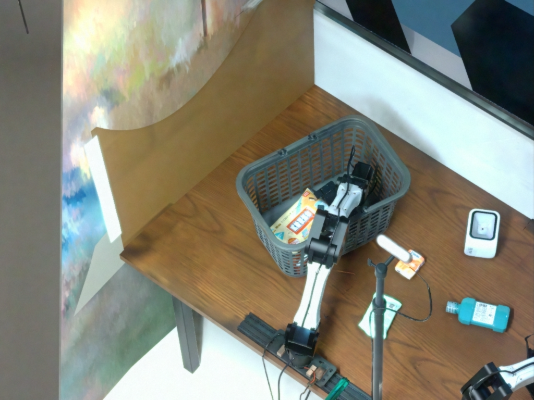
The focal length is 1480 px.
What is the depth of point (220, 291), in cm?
419.2
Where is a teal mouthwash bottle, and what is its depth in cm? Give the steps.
Pixel: (489, 315)
Opposite edges: (457, 308), (507, 320)
Size in pixels = √((507 - 457)² + (320 - 308)²) = 51 px
Physical size ≈ 14.2 cm
Distance from the camera = focal length × physical size / size in pixels = 1480 × 14.2 / 51 = 412.1 cm
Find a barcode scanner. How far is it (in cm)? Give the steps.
Pixel: (475, 235)
Opposite edges: (479, 257), (484, 209)
Size in pixels = √((484 - 479)² + (257 - 209)²) = 48 px
Physical size ≈ 13.7 cm
Distance from the camera = focal length × physical size / size in pixels = 1480 × 13.7 / 48 = 422.4 cm
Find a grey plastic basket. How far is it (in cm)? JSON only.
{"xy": [368, 214], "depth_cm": 405.1}
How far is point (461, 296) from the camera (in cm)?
416.7
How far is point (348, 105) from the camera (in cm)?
450.6
